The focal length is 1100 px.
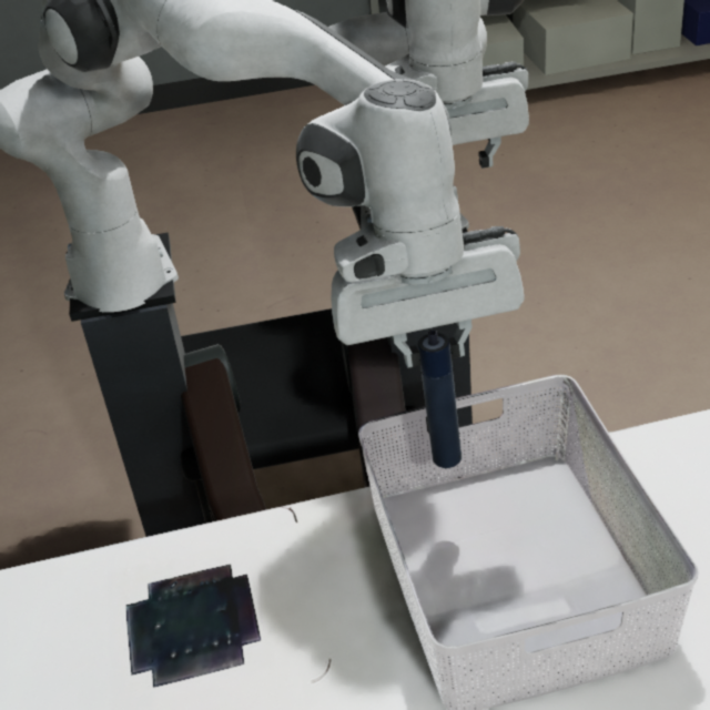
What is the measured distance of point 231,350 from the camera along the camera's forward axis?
2.20 meters

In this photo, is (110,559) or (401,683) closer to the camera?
(401,683)

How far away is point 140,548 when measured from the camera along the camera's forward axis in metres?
1.38

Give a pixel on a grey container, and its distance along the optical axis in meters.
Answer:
(574, 608), 1.237 meters

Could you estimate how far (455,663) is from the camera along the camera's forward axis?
1086 mm

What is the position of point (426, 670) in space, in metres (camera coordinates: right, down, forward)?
(0.077, 0.342, 1.196)

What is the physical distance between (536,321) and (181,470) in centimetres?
124.9

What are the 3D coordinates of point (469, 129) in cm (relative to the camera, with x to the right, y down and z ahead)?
(14.5, -28.5, 139.3)

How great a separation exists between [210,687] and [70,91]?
33.99 inches

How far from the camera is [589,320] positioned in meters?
2.90

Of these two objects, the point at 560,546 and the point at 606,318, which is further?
the point at 606,318

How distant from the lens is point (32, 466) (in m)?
2.65

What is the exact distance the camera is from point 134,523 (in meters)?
2.47

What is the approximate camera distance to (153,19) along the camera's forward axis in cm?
120.7

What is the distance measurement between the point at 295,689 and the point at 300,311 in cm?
192.9

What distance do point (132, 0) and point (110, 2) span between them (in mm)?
49

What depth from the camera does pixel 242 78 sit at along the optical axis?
48.66 inches

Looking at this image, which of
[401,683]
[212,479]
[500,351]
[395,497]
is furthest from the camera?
[500,351]
